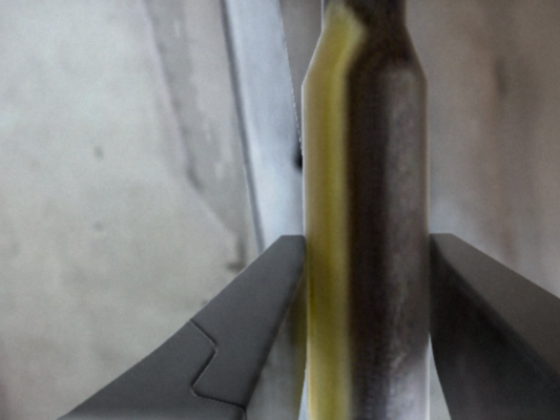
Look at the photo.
Question: From this vantage point, how far off is point (x=237, y=329) in m? Round it. Number only.
Answer: 0.07

Question: whether point (x=367, y=85) is farther from the viewer than point (x=246, y=324)
Answer: Yes.

Question: What distance separates point (x=270, y=407) from the camera in m? Round it. Number only.
Answer: 0.07

Question: Does point (x=340, y=407) lie beyond 0.21 metres of the camera?
Answer: No.

Question: Using depth, how far is point (x=379, y=232) from point (x=367, y=85) in m? Round it. Number only.
Answer: 0.02

